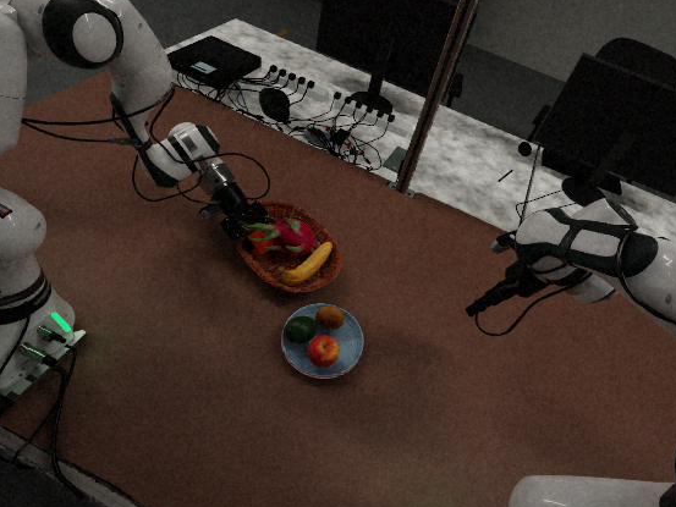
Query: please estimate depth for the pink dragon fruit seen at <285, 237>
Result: 1162 mm.
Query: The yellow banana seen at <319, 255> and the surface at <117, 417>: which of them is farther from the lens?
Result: The yellow banana seen at <319, 255>.
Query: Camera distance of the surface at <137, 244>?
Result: 1185 mm.
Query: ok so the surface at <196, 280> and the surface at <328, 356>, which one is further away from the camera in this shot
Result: The surface at <196, 280>.
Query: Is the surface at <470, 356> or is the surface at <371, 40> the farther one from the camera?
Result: The surface at <371, 40>.
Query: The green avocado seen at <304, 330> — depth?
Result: 1002 mm.
